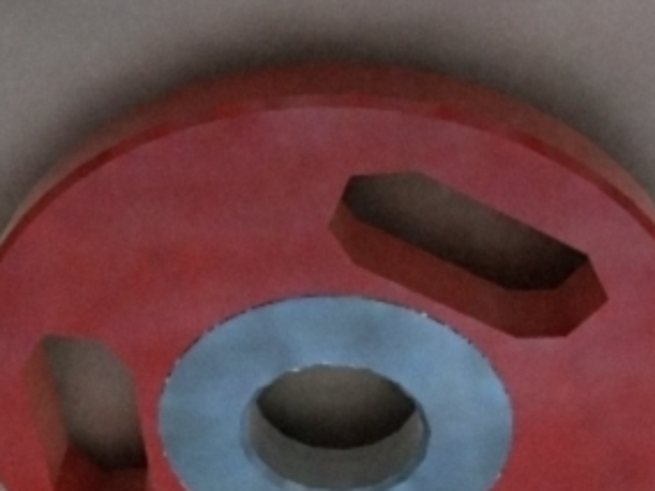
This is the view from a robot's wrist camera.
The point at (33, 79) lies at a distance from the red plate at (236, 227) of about 2.8 centimetres.
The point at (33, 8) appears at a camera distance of 11.8 centimetres.
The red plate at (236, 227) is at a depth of 12.2 centimetres.
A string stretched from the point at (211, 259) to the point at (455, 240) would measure 3.3 centimetres.
